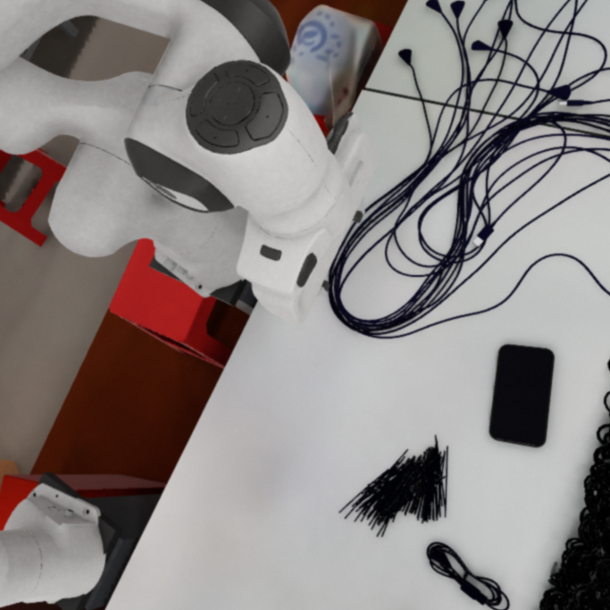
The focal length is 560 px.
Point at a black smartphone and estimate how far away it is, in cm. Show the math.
Position in the image: (511, 391)
Edge pixels: (516, 444), (527, 345)
Span in the image = √((527 - 516)² + (444 - 345)²) = 100 px
Real span ≈ 14.0 cm
Depth = focal length · real span / span in the image = 560 · 14.0 / 100 = 78.4 cm
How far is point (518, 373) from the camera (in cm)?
79.6
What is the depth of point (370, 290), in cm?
92.8
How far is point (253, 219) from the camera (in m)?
0.514
